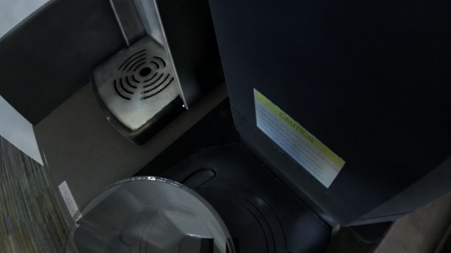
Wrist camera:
For alignment with the dispenser drip tray at pixel (126, 95), is a rightward move of the end effector required? Answer in JSON.
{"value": false}
Up or down from the gripper's aim in the wrist cam: how far to the dispenser drip tray at pixel (126, 95) (cm)? Answer in JSON. Positive means down.
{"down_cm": -7.4}
How far must you still advance to be level with the dispenser drip tray at pixel (126, 95) (cm)? Answer in JSON.
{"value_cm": 21.8}
